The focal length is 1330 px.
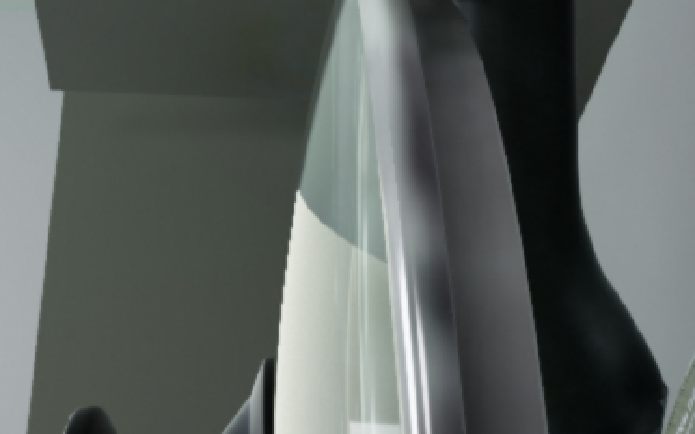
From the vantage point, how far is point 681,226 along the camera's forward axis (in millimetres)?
600

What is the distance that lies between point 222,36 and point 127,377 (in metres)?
0.344

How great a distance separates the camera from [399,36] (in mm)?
150

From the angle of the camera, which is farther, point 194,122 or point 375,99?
point 194,122

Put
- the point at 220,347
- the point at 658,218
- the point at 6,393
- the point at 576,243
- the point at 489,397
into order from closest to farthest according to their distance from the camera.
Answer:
the point at 489,397 < the point at 576,243 < the point at 658,218 < the point at 220,347 < the point at 6,393

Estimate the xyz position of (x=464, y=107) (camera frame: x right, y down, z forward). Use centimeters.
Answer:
(1.4, -1.3, 15.8)

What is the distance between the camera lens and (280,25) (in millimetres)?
1271

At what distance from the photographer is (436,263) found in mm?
130

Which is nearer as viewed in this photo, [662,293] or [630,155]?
[662,293]

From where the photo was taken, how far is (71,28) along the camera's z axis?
127.1 cm

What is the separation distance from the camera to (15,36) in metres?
1.890

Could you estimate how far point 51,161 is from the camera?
179.4cm

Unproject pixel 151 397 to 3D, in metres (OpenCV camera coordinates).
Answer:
(-0.189, 0.175, 1.297)

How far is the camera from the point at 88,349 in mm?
1316

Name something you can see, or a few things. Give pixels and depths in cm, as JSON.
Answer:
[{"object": "clear glass pot lid", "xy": [358, 393], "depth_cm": 14.1}]

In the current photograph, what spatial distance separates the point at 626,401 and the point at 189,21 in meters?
1.088

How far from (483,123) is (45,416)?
1.180 metres

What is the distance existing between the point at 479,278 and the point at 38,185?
5.538ft
